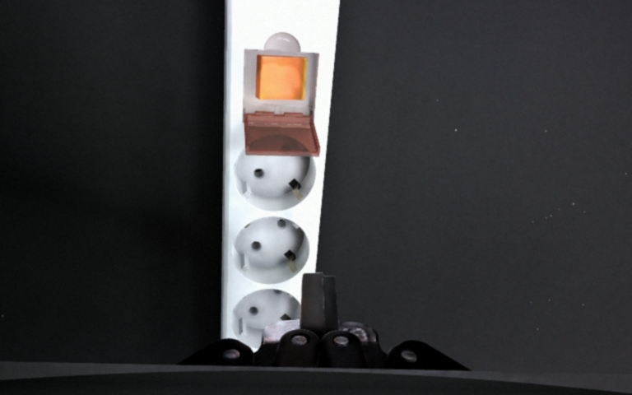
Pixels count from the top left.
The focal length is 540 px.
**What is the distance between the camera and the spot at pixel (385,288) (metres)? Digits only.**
0.344

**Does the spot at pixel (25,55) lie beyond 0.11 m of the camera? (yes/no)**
yes

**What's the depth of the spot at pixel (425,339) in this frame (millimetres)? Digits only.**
366

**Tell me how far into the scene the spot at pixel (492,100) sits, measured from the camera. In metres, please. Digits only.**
0.304

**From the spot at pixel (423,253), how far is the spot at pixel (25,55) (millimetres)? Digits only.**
244

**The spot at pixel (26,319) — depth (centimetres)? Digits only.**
31.5

